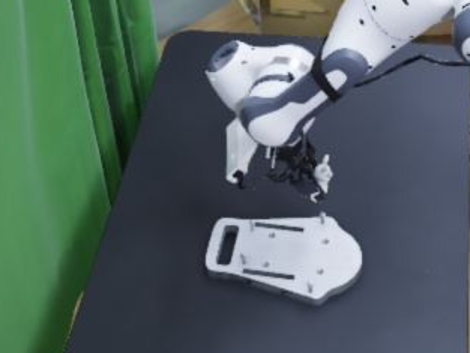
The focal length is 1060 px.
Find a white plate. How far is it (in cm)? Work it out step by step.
Pixel: (310, 272)
Edges: (213, 230), (361, 270)
Size in pixels = √((361 − 213)² + (270 − 230)²) = 153 px
Real size ≈ 28.6 cm
Distance from the camera = focal length × real size ÷ size in pixels = 1060 × 28.6 ÷ 153 = 198.1 cm
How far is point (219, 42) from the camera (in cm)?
244.0
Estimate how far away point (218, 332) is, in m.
1.86
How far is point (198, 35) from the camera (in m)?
2.47
